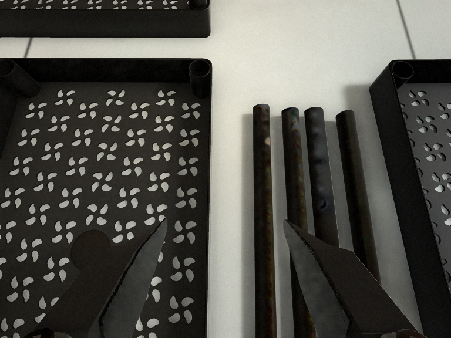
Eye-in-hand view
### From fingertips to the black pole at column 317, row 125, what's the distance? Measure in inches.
7.1

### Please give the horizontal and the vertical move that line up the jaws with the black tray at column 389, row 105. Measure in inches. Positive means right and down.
6.4, -1.7

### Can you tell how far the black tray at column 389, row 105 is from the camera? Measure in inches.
9.7

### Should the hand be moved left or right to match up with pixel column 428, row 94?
right

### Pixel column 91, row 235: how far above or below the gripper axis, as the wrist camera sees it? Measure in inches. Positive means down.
2.7

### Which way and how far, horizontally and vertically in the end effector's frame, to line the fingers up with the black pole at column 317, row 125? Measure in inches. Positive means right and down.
3.6, -1.0

